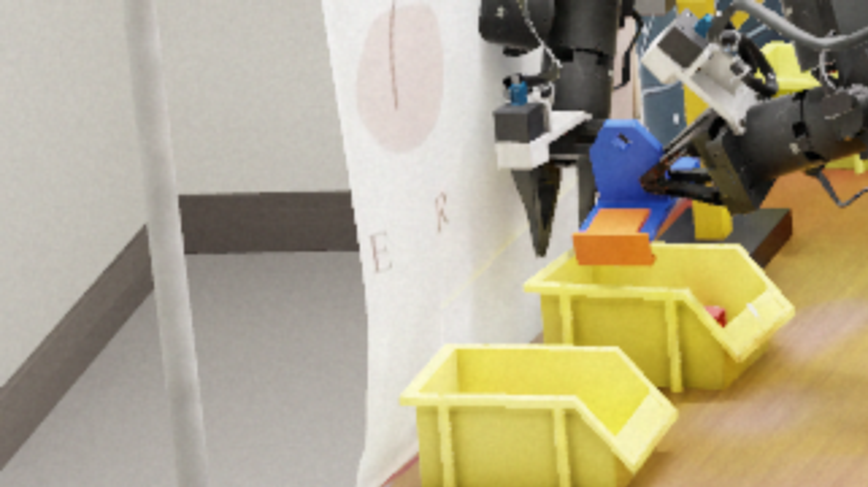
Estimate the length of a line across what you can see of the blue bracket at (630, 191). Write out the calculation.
Real size ≈ 10.5 cm
Edge pixels: (614, 265), (644, 127)
Apparent size = sqrt((644 - 614)^2 + (265 - 127)^2) = 141 px
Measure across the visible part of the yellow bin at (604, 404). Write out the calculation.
Real size ≈ 18.8 cm
Edge pixels: (416, 423), (673, 423)
Apparent size = 673 - 416 = 257 px
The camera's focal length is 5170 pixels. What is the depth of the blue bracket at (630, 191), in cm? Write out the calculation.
Distance from the camera = focal length * real size / apparent size = 5170 * 10.5 / 141 = 385.0 cm
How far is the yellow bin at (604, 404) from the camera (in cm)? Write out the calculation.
Distance from the camera = focal length * real size / apparent size = 5170 * 18.8 / 257 = 378.2 cm
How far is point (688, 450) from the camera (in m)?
3.783
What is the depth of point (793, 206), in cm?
433.3
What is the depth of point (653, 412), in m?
3.746
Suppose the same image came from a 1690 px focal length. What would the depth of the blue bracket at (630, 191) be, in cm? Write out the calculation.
Distance from the camera = focal length * real size / apparent size = 1690 * 10.5 / 141 = 125.9 cm
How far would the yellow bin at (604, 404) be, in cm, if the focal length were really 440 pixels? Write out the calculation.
Distance from the camera = focal length * real size / apparent size = 440 * 18.8 / 257 = 32.2 cm
